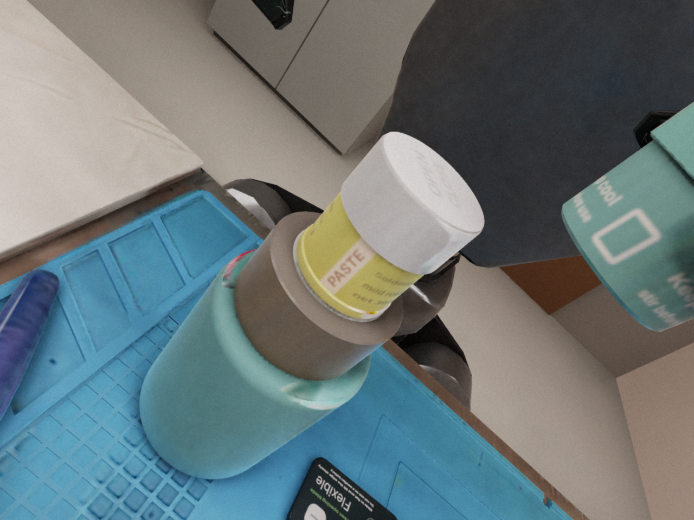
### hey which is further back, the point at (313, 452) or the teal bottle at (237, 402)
point at (313, 452)

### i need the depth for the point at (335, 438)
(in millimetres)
218

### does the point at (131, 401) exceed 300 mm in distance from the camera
No

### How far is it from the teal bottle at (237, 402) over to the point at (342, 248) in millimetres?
59

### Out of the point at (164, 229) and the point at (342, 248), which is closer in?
point at (342, 248)

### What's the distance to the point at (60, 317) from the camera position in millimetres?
174

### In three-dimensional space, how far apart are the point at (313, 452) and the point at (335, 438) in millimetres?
16

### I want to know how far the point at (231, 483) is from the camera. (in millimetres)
175

